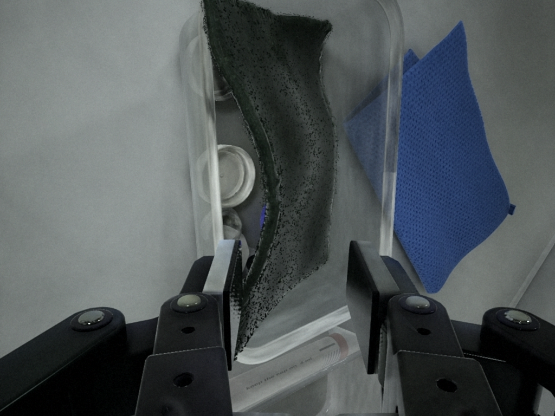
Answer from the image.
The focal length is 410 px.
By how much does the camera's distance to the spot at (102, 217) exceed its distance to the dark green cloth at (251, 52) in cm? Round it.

4 cm

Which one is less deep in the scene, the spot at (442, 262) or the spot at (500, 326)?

the spot at (500, 326)

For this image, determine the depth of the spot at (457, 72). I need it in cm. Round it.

29 cm

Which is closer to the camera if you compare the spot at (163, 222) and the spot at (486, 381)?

the spot at (486, 381)

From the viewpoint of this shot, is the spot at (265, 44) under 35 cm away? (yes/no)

yes

